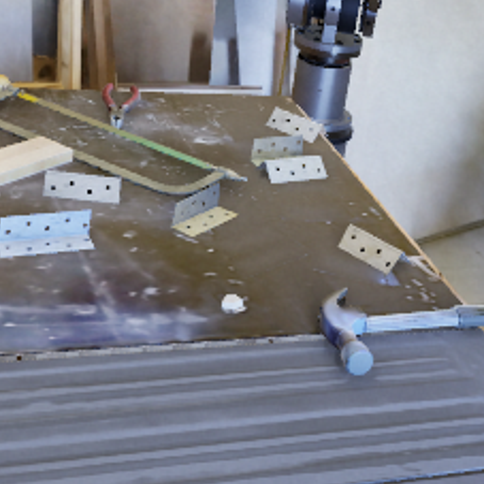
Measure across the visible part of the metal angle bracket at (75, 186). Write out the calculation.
Physical size ≈ 8.3 cm
Edges: (44, 183), (118, 191)
Apparent size = √((118 − 44)² + (191 − 183)²) = 74 px
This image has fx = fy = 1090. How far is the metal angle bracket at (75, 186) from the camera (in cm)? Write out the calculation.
Distance from the camera = focal length × physical size ÷ apparent size = 1090 × 8.3 ÷ 74 = 122.3 cm
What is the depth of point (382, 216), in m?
1.343
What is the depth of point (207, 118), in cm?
154.1
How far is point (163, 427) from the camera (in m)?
0.890
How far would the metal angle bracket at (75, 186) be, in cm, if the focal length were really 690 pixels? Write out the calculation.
Distance from the camera = focal length × physical size ÷ apparent size = 690 × 8.3 ÷ 74 = 77.4 cm
